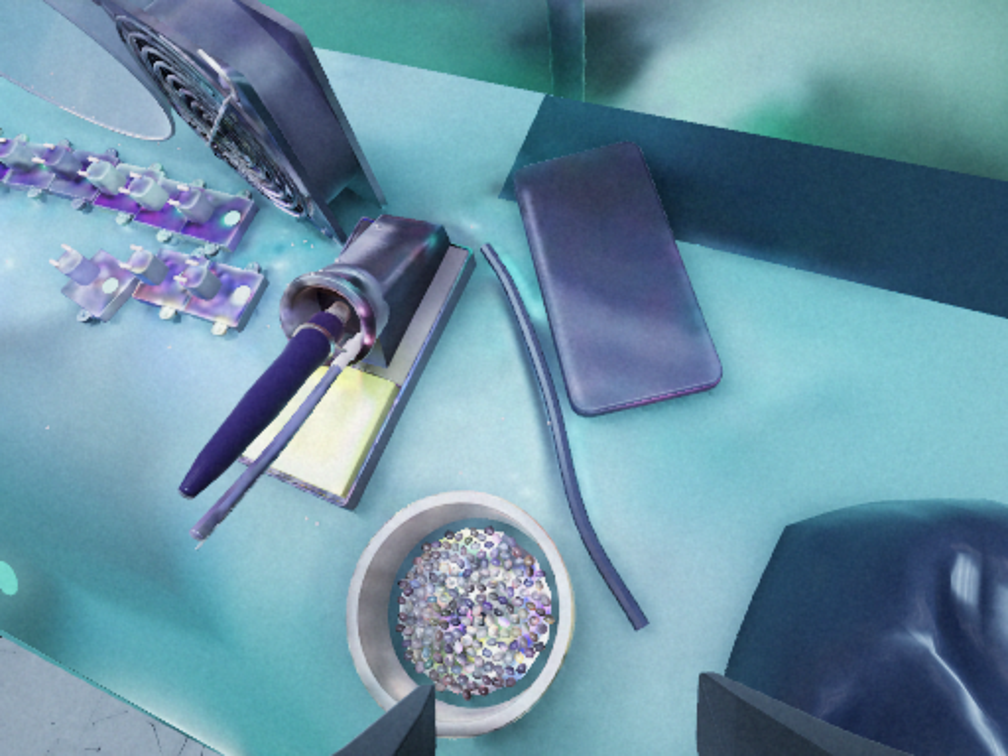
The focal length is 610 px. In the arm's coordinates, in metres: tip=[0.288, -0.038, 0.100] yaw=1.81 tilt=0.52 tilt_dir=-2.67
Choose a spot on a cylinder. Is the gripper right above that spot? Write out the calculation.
Cylinder: pixel (367, 623)
Spot straight below the gripper: (579, 659)
Error right in the image ≈ -0.086 m
Error up in the image ≈ 0.015 m
Image right, in the arm's axes = (cos(yaw), sin(yaw)) = (cos(1.81), sin(1.81)) = (-0.237, 0.972)
Image up, in the arm's axes = (-sin(yaw), cos(yaw)) = (-0.972, -0.237)
Move = error right × image right + error up × image up = -0.086 × (-0.237, 0.972) + 0.015 × (-0.972, -0.237) = (0.006, -0.087) m
Goal = tip + move = (0.288, -0.038) + (0.006, -0.087) = (0.294, -0.125) m
Distance to move = √(0.006² + (-0.087)²) = 0.087 m
Lined up (within 0.02 m)? 0.087 ≥ 0.02, so no
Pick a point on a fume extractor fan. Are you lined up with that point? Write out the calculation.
Fume extractor fan: pixel (247, 54)
Spot straight below the gripper: (579, 659)
Error right in the image ≈ -0.134 m
Error up in the image ≈ 0.248 m
Image right, in the arm's axes = (cos(yaw), sin(yaw)) = (cos(1.81), sin(1.81)) = (-0.237, 0.972)
Image up, in the arm's axes = (-sin(yaw), cos(yaw)) = (-0.972, -0.237)
Move = error right × image right + error up × image up = -0.134 × (-0.237, 0.972) + 0.248 × (-0.972, -0.237) = (-0.209, -0.189) m
Goal = tip + move = (0.288, -0.038) + (-0.209, -0.189) = (0.079, -0.227) m
Distance to move = √((-0.209)² + (-0.189)²) = 0.282 m
Lined up (within 0.02 m)? 0.282 ≥ 0.02, so no
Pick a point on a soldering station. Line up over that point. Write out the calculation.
Soldering station: pixel (398, 272)
Spot straight below the gripper: (579, 659)
Error right in the image ≈ -0.079 m
Error up in the image ≈ 0.172 m
Image right, in the arm's axes = (cos(yaw), sin(yaw)) = (cos(1.81), sin(1.81)) = (-0.237, 0.972)
Image up, in the arm's axes = (-sin(yaw), cos(yaw)) = (-0.972, -0.237)
Move = error right × image right + error up × image up = -0.079 × (-0.237, 0.972) + 0.172 × (-0.972, -0.237) = (-0.148, -0.118) m
Goal = tip + move = (0.288, -0.038) + (-0.148, -0.118) = (0.140, -0.156) m
Distance to move = √((-0.148)² + (-0.118)²) = 0.189 m
Already lined up (within 0.02 m)? 0.189 ≥ 0.02, so no
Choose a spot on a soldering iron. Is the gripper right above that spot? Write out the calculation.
Soldering iron: pixel (227, 441)
Spot straight below the gripper: (579, 659)
Error right in the image ≈ -0.111 m
Error up in the image ≈ 0.070 m
Image right, in the arm's axes = (cos(yaw), sin(yaw)) = (cos(1.81), sin(1.81)) = (-0.237, 0.972)
Image up, in the arm's axes = (-sin(yaw), cos(yaw)) = (-0.972, -0.237)
Move = error right × image right + error up × image up = -0.111 × (-0.237, 0.972) + 0.070 × (-0.972, -0.237) = (-0.042, -0.124) m
Goal = tip + move = (0.288, -0.038) + (-0.042, -0.124) = (0.246, -0.162) m
Distance to move = √((-0.042)² + (-0.124)²) = 0.131 m
Lined up (within 0.02 m)? 0.131 ≥ 0.02, so no
